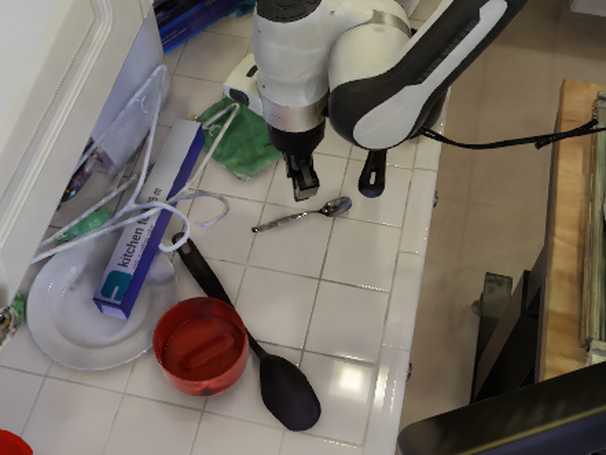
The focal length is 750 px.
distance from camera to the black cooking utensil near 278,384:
998 millimeters
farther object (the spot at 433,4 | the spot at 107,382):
the spot at 433,4
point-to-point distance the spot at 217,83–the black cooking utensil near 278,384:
560 millimeters
